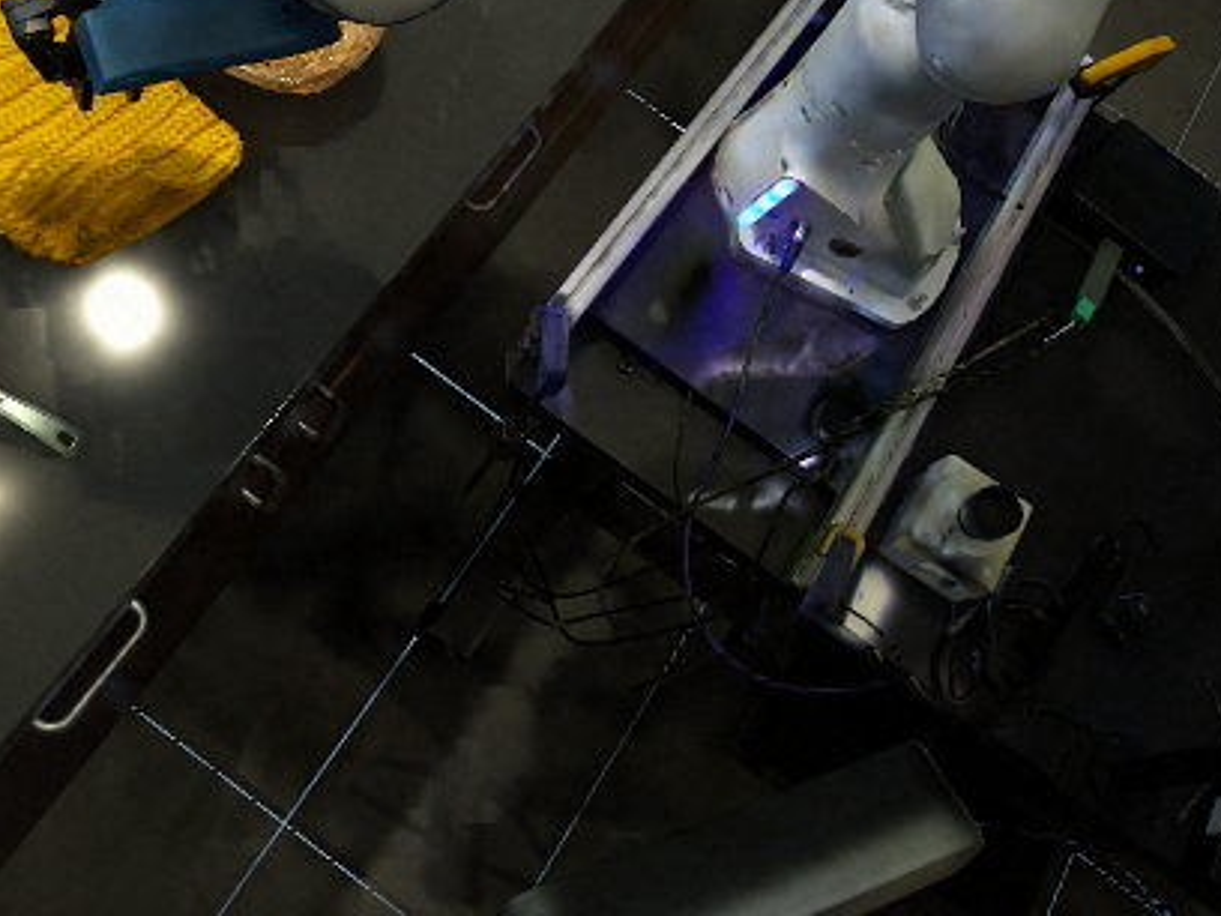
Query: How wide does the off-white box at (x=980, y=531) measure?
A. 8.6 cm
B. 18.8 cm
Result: A
